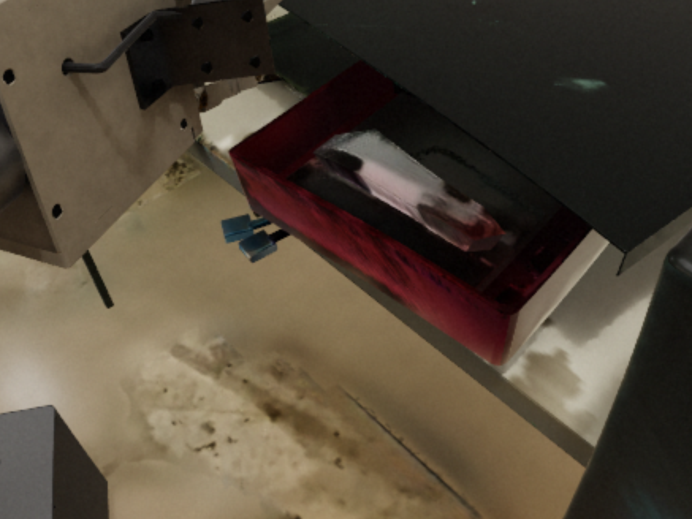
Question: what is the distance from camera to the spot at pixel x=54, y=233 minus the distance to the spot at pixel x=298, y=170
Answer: -21.3 cm

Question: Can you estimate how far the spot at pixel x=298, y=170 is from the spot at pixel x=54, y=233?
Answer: 22.4 cm

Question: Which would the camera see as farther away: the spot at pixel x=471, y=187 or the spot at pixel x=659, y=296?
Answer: the spot at pixel x=471, y=187

